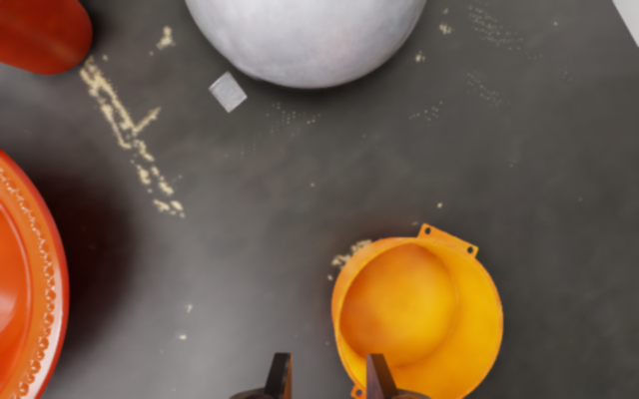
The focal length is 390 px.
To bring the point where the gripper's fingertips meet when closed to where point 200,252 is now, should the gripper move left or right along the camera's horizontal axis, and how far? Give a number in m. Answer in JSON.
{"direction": "left", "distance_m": 0.073}

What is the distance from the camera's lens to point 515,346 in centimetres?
24.2

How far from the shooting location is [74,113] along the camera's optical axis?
222 millimetres

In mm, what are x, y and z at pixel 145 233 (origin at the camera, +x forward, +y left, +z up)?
(224, 99, -20)

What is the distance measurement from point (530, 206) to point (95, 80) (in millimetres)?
270

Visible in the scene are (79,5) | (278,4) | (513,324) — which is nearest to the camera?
(278,4)

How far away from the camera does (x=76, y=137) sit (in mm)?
221

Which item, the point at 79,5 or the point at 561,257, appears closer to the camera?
the point at 79,5

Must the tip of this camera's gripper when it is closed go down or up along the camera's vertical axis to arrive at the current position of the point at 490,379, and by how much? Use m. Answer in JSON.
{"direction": "down", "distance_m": 0.038}

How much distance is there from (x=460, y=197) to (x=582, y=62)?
118 mm

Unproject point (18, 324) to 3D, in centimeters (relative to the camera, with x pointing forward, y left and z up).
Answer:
(21.4, 16.4, -6.8)

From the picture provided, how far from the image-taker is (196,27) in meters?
0.229

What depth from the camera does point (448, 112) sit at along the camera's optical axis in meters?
0.241

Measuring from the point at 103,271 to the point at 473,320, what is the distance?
21.0cm

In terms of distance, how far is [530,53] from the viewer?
0.247 m

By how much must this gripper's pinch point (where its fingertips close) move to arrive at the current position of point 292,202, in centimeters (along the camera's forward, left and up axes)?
(7.3, 2.0, 7.0)

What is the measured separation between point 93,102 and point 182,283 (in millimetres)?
115

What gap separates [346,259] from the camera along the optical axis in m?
0.234

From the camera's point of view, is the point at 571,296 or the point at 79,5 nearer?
the point at 79,5

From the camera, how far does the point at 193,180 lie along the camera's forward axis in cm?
22.7

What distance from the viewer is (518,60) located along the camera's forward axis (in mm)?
246

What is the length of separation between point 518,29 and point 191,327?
269 millimetres

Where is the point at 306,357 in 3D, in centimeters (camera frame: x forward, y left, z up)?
(23.0, 0.8, -9.3)

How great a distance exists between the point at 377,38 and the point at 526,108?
118 mm

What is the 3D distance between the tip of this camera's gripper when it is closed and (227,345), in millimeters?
90

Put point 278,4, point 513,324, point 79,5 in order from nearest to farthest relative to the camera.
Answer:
point 278,4 → point 79,5 → point 513,324

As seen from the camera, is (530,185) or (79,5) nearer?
(79,5)
